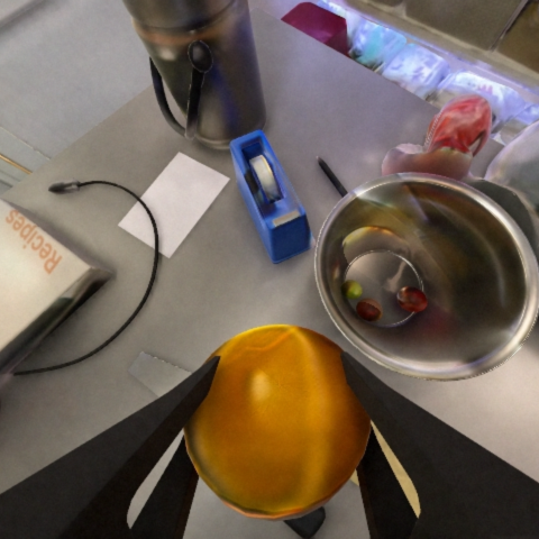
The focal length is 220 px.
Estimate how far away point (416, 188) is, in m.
0.211
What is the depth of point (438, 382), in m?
0.251
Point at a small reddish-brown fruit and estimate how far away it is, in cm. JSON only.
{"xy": [370, 312], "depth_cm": 24.9}
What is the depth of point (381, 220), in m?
0.254
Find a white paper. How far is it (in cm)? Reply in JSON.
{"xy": [194, 190], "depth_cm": 34.0}
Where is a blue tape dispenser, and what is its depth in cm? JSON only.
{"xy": [265, 192], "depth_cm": 24.2}
